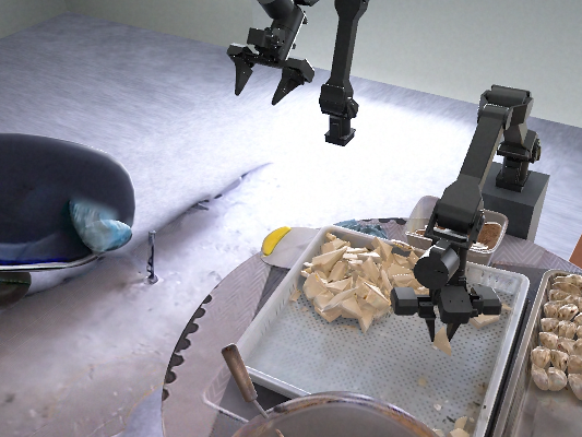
From where the picture was taken, the ladle at (240,371) is about 0.95 m away.
Seen from the camera, the spot at (246,309) lies at a depth of 1.30 m.
As far as I can tell, the spot at (149,281) is 2.36 m from the camera.
Seen from the camera, the spot at (81,202) lies at a depth of 2.02 m.
Seen from the camera, the spot at (436,322) lies at a depth of 1.23 m.
